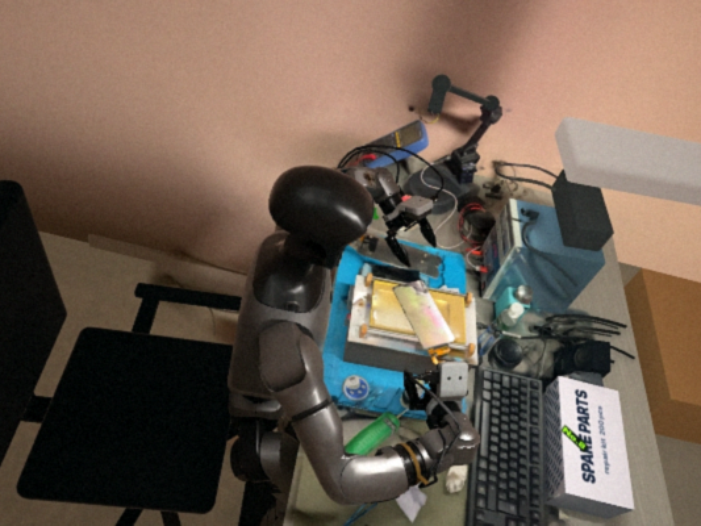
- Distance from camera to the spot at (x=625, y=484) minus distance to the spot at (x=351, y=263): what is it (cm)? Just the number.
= -31.3
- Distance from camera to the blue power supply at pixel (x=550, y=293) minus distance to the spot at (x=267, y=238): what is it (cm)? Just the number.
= 39.6
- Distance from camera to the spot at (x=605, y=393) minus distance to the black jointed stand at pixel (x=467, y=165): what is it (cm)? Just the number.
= -34.3
